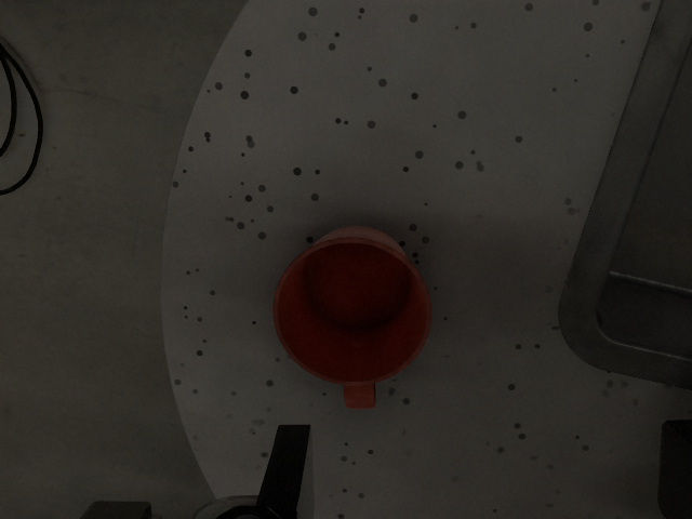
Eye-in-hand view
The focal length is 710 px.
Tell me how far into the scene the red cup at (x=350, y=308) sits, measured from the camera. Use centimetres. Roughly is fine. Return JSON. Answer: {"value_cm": 30}
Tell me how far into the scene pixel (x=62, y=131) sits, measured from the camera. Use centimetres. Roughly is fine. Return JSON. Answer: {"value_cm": 86}
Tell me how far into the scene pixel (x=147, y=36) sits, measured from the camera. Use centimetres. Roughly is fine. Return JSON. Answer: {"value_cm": 82}
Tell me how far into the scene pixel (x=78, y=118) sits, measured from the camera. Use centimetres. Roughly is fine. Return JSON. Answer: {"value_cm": 85}
